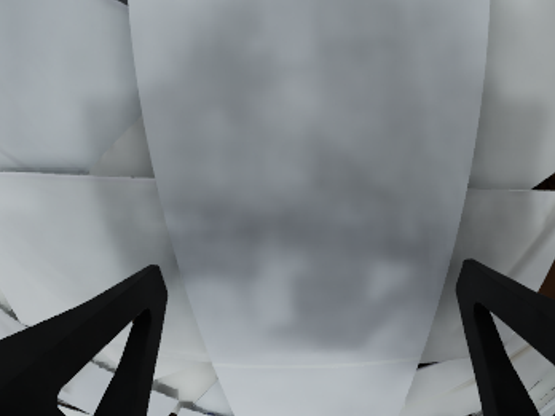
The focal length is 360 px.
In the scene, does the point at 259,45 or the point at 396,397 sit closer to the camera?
the point at 259,45

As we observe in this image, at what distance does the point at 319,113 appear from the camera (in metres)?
0.091

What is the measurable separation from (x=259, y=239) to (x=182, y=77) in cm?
5.5

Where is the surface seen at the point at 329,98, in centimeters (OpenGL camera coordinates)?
(1.3, 2.9, -8.9)

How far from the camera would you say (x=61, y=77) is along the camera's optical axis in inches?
3.75

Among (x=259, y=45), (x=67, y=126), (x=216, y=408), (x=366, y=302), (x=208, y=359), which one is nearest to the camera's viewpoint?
(x=259, y=45)

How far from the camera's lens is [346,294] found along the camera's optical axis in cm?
12.5

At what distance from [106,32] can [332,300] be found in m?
0.118

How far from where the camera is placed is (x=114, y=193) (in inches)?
4.39

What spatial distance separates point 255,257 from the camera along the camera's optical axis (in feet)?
0.387

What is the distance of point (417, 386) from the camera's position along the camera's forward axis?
176 millimetres

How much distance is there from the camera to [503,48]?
80 mm

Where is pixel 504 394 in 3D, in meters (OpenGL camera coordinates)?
(0.063, -0.056, -0.078)

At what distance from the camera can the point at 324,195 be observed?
10.4 cm

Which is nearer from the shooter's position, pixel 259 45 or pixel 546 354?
pixel 546 354

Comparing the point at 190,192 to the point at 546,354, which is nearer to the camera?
the point at 546,354

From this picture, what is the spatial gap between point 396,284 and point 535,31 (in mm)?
98

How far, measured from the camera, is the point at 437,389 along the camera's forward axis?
179 millimetres

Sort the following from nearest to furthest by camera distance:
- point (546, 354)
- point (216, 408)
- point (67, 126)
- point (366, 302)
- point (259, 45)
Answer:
point (546, 354) → point (259, 45) → point (67, 126) → point (366, 302) → point (216, 408)

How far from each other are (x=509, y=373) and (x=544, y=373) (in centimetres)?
16.6

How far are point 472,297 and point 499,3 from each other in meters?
0.088

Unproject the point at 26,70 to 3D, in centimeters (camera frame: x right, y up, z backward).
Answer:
(-8.7, 4.4, -9.4)

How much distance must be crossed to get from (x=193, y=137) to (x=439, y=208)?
0.255ft
